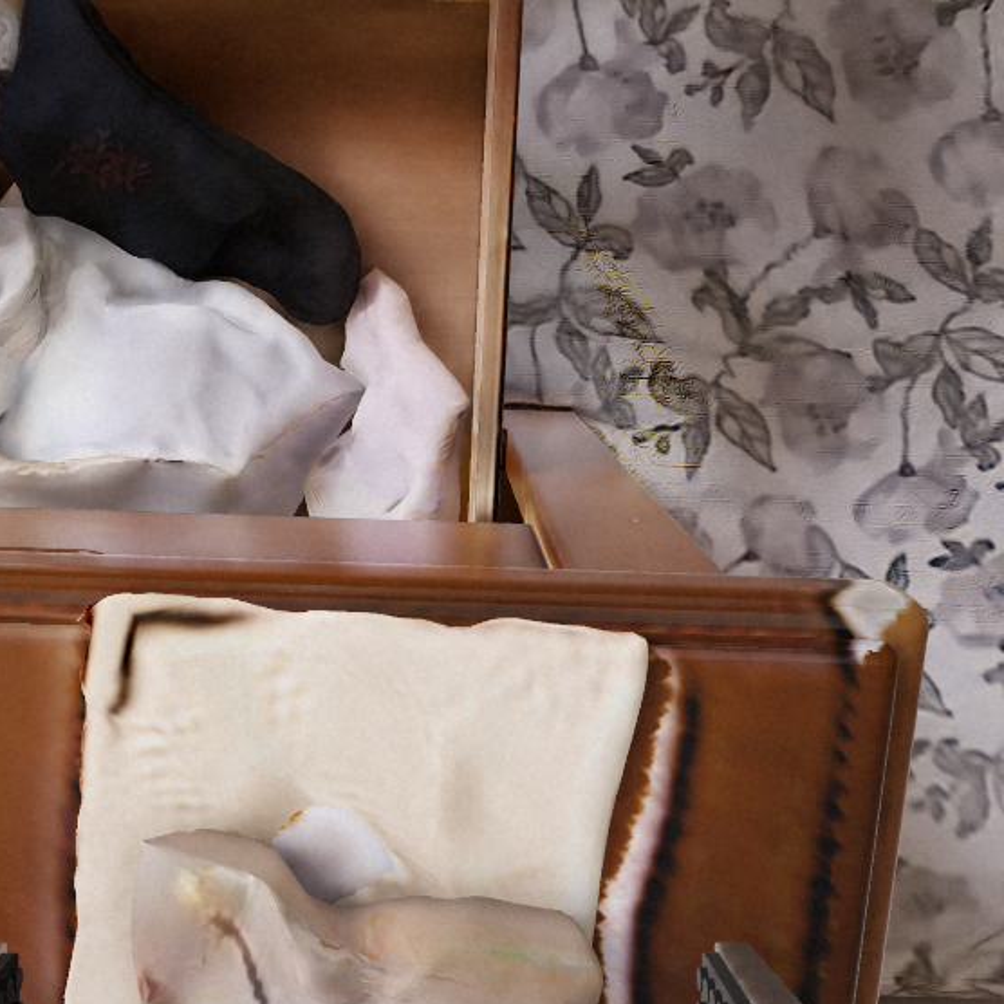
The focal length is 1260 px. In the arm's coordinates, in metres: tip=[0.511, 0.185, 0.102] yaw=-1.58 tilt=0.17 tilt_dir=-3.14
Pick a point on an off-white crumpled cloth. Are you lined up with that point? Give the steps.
Off-white crumpled cloth: pixel (490, 988)
Where the gripper would land: (379, 813)
Gap right in the picture ≈ 0.021 m
Gap up in the picture ≈ -0.024 m
Picture right, in the arm's axes = (cos(yaw), sin(yaw)) = (cos(-1.58), sin(-1.58)) = (-0.009, -1.000)
Picture up, in the arm's axes = (-sin(yaw), cos(yaw)) = (1.000, -0.009)
Move = gap right * picture right + gap up * picture up = 0.021 * (-0.009, -1.000) + (-0.024) * (1.000, -0.009) = (-0.024, -0.021) m
Goal = tip + move = (0.511, 0.185) + (-0.024, -0.021) = (0.487, 0.164) m
Distance to move = sqrt((-0.024)^2 + (-0.021)^2) = 0.032 m
Lined up (within 0.02 m)? 0.032 >= 0.02, so no
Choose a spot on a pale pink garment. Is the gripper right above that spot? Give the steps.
Pale pink garment: pixel (383, 483)
Where the gripper would land: (379, 813)
Gap right in the picture ≈ -0.007 m
Gap up in the picture ≈ 0.021 m
Picture right, in the arm's axes = (cos(yaw), sin(yaw)) = (cos(-1.58), sin(-1.58)) = (-0.009, -1.000)
Picture up, in the arm's axes = (-sin(yaw), cos(yaw)) = (1.000, -0.009)
Move = gap right * picture right + gap up * picture up = -0.007 * (-0.009, -1.000) + 0.021 * (1.000, -0.009) = (0.021, 0.007) m
Goal = tip + move = (0.511, 0.185) + (0.021, 0.007) = (0.532, 0.192) m
Distance to move = sqrt(0.021^2 + 0.007^2) = 0.022 m
Lined up (within 0.02 m)? 0.022 >= 0.02, so no
